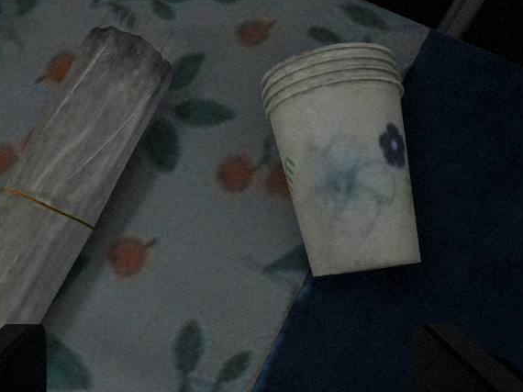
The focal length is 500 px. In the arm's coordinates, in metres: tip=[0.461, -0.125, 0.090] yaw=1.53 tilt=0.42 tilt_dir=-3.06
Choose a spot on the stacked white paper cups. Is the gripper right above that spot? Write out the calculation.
Stacked white paper cups: pixel (343, 185)
Spot straight below the gripper: (244, 359)
Error right in the picture ≈ 0.046 m
Error up in the picture ≈ 0.073 m
Picture right, in the arm's axes = (cos(yaw), sin(yaw)) = (cos(1.53), sin(1.53)) = (0.041, 0.999)
Picture up, in the arm's axes = (-sin(yaw), cos(yaw)) = (-0.999, 0.041)
Move = error right · picture right + error up · picture up = 0.046 · (0.041, 0.999) + 0.073 · (-0.999, 0.041) = (-0.071, 0.049) m
Target = tip + move = (0.461, -0.125) + (-0.071, 0.049) = (0.390, -0.076) m
Length of the move = √((-0.071)² + 0.049²) = 0.086 m
Lined up (within 0.02 m)? 0.086 ≥ 0.02, so no
